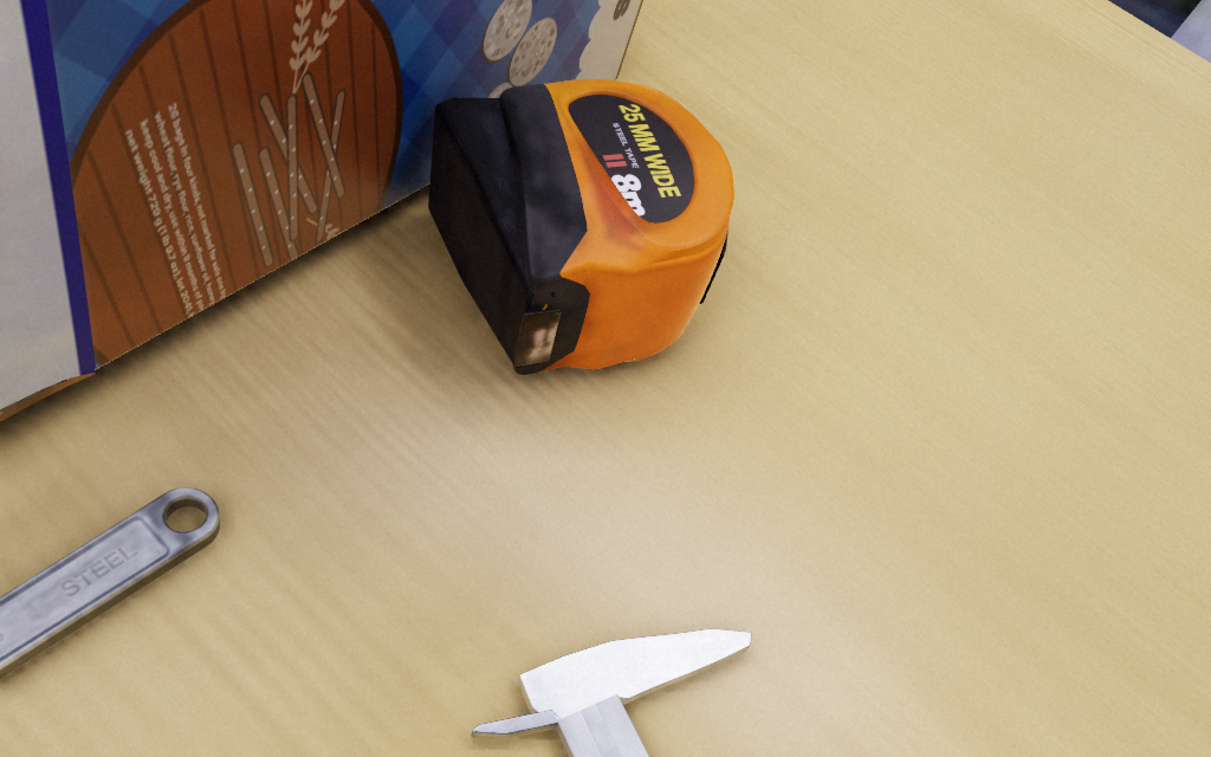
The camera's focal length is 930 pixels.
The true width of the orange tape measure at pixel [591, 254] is 88 mm.
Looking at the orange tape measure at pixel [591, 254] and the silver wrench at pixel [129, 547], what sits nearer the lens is the silver wrench.
